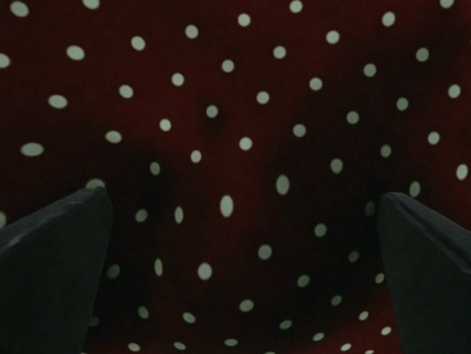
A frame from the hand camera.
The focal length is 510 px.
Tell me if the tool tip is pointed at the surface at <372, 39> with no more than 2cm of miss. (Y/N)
N.
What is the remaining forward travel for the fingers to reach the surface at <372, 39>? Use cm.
3.7
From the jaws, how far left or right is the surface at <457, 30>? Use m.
right: 0.060
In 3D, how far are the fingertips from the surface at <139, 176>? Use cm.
4.6
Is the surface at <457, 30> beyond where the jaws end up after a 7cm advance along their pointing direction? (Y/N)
N.
